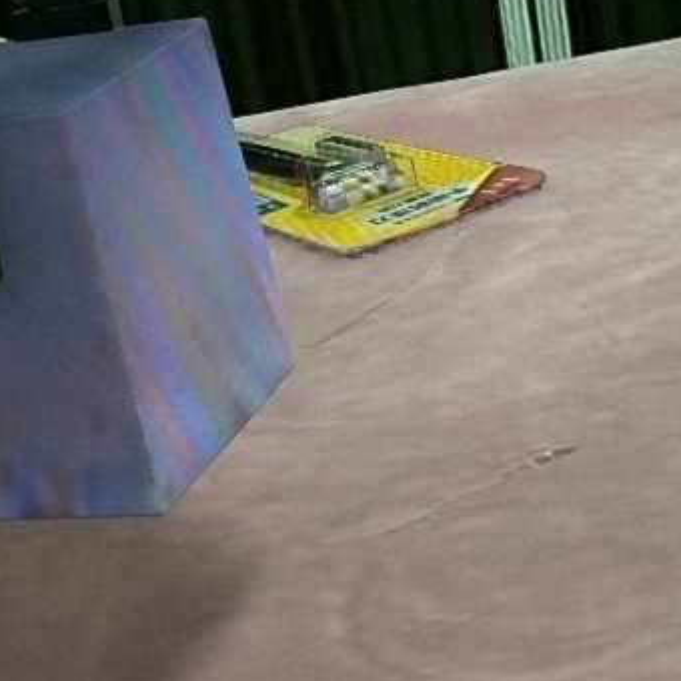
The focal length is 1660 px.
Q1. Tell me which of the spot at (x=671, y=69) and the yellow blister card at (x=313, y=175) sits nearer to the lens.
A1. The yellow blister card at (x=313, y=175) is closer.

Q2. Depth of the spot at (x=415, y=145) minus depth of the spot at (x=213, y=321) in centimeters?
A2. By about 40.6 cm.

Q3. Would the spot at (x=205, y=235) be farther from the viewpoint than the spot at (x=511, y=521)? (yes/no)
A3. no

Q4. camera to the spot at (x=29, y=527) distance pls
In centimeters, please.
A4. Looks like 43.8 cm.

